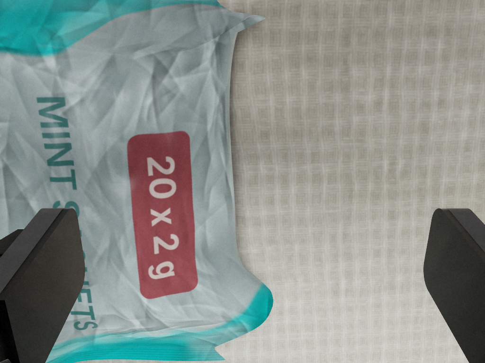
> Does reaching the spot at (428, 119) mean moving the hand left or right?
right
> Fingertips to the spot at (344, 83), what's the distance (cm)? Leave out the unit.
12.8
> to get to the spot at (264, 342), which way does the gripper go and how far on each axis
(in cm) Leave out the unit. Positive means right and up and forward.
+1.0, -13.3, +10.5
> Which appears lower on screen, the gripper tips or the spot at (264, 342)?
the spot at (264, 342)
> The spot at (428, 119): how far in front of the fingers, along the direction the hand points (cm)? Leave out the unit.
12.2
